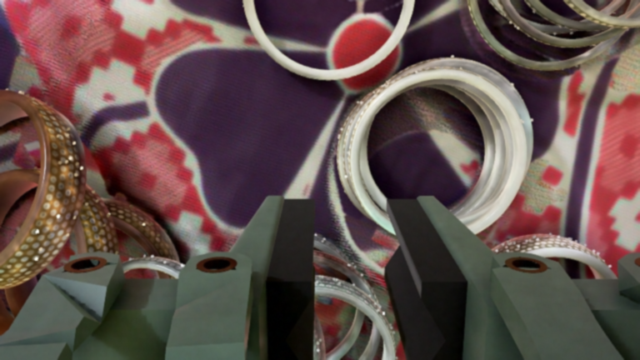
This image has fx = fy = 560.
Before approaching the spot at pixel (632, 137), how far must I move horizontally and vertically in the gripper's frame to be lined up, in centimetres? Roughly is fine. right: 12cm / up: 1cm
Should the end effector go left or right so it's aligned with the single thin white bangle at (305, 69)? left
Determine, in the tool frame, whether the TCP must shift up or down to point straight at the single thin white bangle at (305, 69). up
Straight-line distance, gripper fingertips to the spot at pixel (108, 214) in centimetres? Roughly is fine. around 11cm
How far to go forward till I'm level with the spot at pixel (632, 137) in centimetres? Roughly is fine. around 9cm
